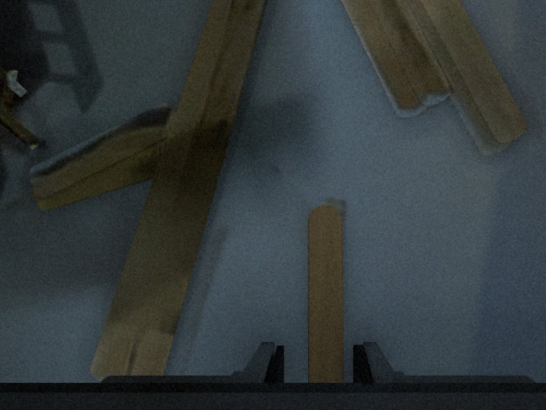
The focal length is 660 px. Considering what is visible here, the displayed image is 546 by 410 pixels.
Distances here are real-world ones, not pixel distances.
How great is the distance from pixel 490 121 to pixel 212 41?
9.1cm

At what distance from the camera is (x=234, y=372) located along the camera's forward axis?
0.15m

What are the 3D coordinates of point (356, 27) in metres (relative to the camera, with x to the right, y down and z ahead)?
(0.027, -0.058, 0.210)

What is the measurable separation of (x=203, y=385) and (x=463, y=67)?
0.14 metres

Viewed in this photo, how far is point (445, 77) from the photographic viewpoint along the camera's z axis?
0.669 ft

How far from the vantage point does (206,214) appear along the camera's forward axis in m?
0.20

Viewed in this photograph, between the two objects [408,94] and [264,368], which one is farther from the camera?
[408,94]

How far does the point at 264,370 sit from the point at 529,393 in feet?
0.27

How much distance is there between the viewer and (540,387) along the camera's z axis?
0.341 ft

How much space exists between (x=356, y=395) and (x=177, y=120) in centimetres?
12.7

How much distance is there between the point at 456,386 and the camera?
10.5 cm

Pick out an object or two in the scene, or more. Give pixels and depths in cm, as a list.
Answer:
- wooden popsicle stick (325,292): 20.2 cm
- crossed wooden sticks (133,171): 21.1 cm
- wooden craft stick (65,175): 21.0 cm

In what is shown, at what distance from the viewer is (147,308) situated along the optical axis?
203 millimetres

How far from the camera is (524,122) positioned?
0.658ft

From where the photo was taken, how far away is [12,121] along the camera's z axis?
20.4 centimetres

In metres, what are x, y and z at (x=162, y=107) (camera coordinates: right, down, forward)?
(-0.035, -0.031, 0.212)

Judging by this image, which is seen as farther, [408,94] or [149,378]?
[408,94]

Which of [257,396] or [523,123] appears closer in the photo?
[257,396]
